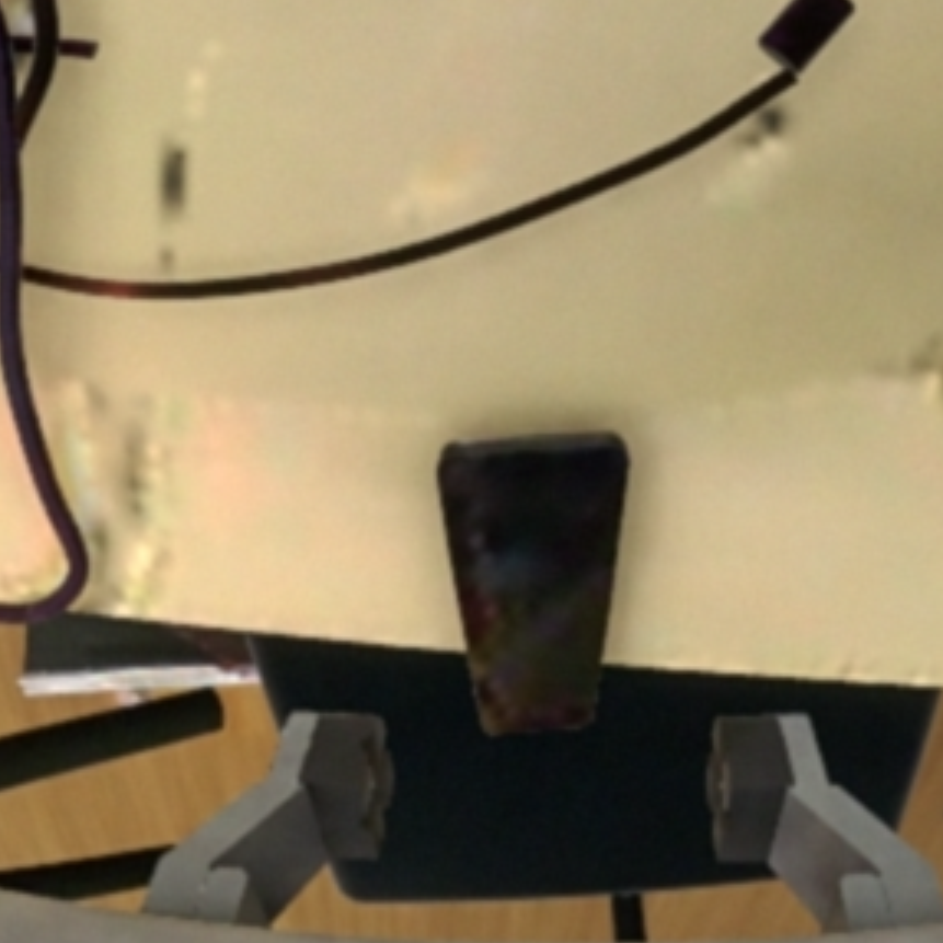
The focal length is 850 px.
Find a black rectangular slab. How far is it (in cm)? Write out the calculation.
Position in the image: (556, 550)
Edges: (454, 589), (613, 576)
Apparent size = √((613 - 454)² + (589 - 576)²) = 160 px
Physical size ≈ 3.6 cm
Distance = focal length · physical size / apparent size = 850 · 3.6 / 160 = 19.1 cm
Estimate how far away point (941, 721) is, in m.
1.24
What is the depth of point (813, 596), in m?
0.21
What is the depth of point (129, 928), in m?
0.08
